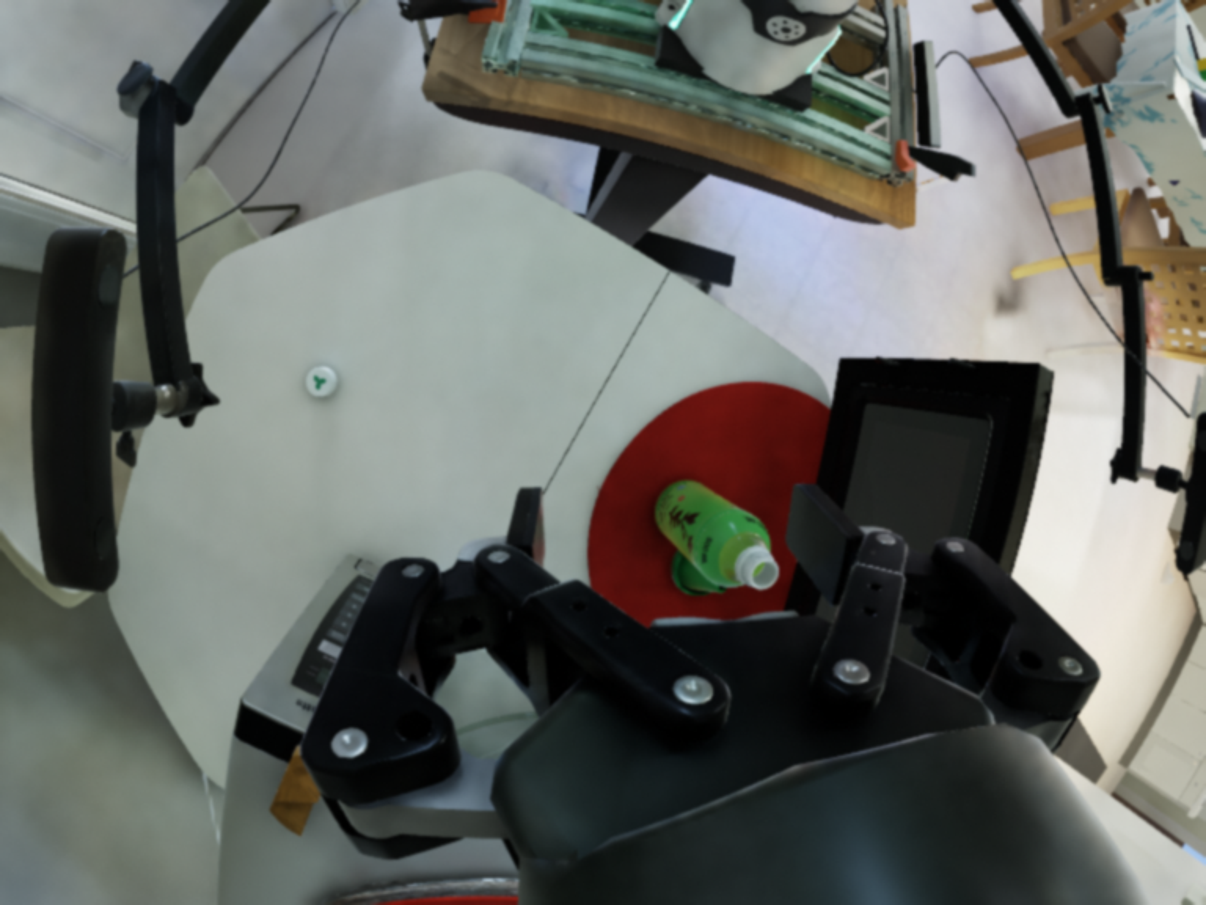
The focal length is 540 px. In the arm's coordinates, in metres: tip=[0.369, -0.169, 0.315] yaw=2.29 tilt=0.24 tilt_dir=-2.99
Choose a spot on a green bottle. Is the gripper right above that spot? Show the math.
Green bottle: at (730, 549)
Where the gripper would land: (554, 408)
Offset right in the picture ≈ 0.121 m
Offset up in the picture ≈ -0.100 m
Picture right, in the arm's axes = (cos(yaw), sin(yaw)) = (cos(2.29), sin(2.29)) = (-0.659, 0.752)
Picture up, in the arm's axes = (-sin(yaw), cos(yaw)) = (-0.752, -0.659)
Move = offset right × picture right + offset up × picture up = 0.121 × (-0.659, 0.752) + (-0.100) × (-0.752, -0.659) = (-0.005, 0.157) m
New position = tip + move = (0.369, -0.169) + (-0.005, 0.157) = (0.364, -0.012) m
Distance to move = √((-0.005)² + 0.157²) = 0.157 m
Lined up (within 0.02 m)? 0.157 ≥ 0.02, so no
